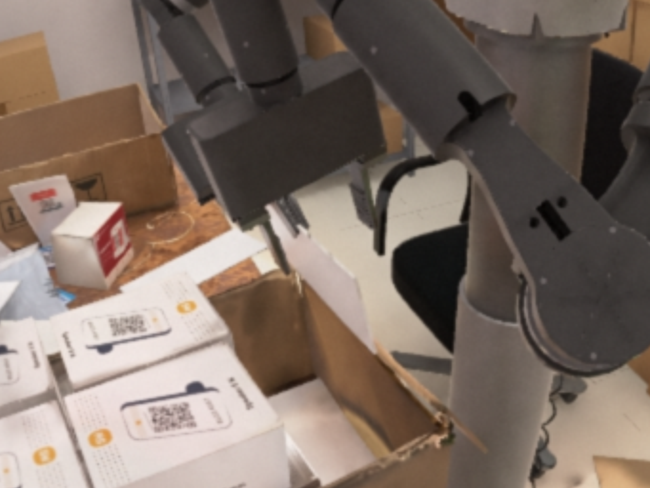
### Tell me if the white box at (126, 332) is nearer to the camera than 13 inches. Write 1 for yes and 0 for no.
0

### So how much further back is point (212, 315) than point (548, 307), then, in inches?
~12.4 inches

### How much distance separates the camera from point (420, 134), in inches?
~15.5 inches

